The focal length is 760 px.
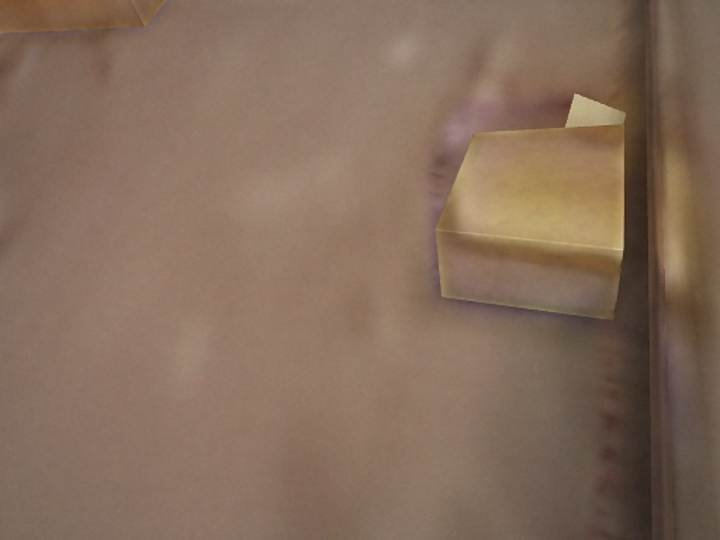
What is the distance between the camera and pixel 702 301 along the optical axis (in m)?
0.153

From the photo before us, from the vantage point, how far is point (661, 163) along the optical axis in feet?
0.619

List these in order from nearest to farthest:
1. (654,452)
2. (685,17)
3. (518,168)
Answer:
1. (654,452)
2. (518,168)
3. (685,17)

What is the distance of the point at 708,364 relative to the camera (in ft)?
0.465

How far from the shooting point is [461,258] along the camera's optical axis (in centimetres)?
19.0

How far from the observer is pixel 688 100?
0.203 metres

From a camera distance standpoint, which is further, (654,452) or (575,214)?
(575,214)

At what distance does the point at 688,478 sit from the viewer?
0.126 metres

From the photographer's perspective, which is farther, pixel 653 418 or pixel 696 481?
pixel 653 418

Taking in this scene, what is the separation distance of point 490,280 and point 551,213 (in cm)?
2.3

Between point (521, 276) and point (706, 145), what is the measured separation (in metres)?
0.057

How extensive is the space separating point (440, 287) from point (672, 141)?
0.069m

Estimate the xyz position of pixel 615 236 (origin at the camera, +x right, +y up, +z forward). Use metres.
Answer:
(0.059, 0.008, 0.175)

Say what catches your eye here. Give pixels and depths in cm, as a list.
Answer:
- small yellow scrap [533,241]: 17.8 cm

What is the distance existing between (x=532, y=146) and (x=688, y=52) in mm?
60

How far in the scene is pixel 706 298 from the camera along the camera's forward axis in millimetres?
153

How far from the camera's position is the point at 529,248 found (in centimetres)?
18.0

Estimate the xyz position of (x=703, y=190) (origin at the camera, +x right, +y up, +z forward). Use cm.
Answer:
(8.0, 1.9, 17.7)
